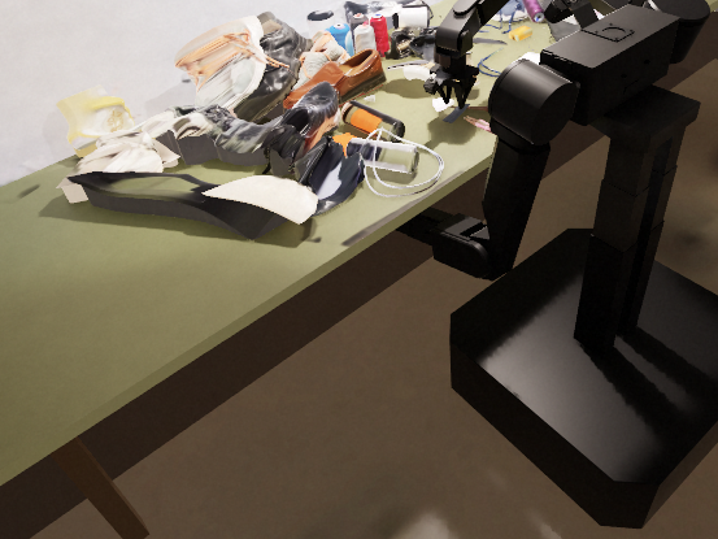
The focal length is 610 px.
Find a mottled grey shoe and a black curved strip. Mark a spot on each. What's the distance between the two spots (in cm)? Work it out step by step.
Mottled grey shoe: pixel (220, 127), depth ~ 144.7 cm
Black curved strip: pixel (185, 187), depth ~ 133.0 cm
Gap across the image ~ 15.2 cm
Depth gap = 144.7 - 133.0 = 11.7 cm
Straight-line distance = sqrt(gap across the image**2 + depth gap**2) = sqrt(15.2**2 + 11.7**2) = 19.2 cm
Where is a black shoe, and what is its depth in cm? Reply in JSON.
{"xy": [299, 134], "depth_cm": 136.9}
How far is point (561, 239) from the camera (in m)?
1.796
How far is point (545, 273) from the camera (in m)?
1.702
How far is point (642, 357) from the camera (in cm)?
146.5
